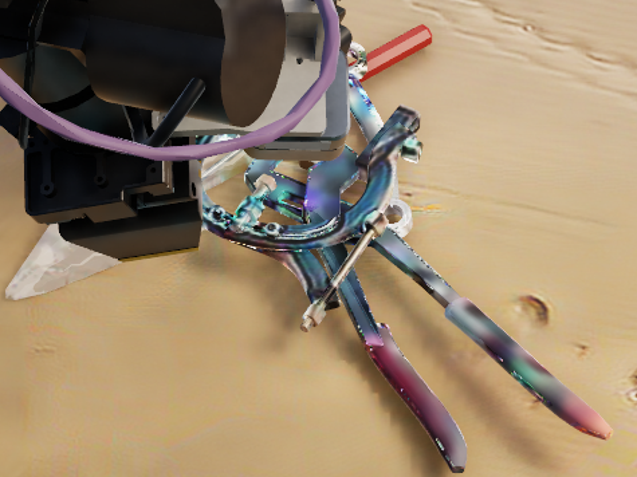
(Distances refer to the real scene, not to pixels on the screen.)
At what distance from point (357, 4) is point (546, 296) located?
0.217 metres

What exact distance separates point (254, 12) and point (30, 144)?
0.157 metres

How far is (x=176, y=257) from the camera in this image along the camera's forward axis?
244.4 cm

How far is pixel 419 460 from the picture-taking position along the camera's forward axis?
2.360 metres

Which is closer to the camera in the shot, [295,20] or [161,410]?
[295,20]

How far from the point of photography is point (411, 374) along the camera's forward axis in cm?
237.9

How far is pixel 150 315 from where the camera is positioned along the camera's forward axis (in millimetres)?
2417

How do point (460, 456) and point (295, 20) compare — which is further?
point (460, 456)

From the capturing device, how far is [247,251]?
244.9 cm

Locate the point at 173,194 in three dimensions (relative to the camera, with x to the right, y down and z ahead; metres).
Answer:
(-0.058, -0.018, 2.094)

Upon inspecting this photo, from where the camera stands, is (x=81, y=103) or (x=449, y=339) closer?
(x=81, y=103)

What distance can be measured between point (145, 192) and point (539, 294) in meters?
0.384

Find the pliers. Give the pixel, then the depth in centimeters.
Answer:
[522,365], 236.6 centimeters

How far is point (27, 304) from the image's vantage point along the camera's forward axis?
2418mm

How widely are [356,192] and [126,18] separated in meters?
0.519

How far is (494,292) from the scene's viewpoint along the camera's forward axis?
2.437 meters

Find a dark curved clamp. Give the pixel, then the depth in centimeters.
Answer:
[407, 119], 248.3 centimeters

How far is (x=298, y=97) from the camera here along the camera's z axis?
2.071 m

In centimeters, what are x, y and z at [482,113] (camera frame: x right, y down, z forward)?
(8.0, -6.1, 252.2)
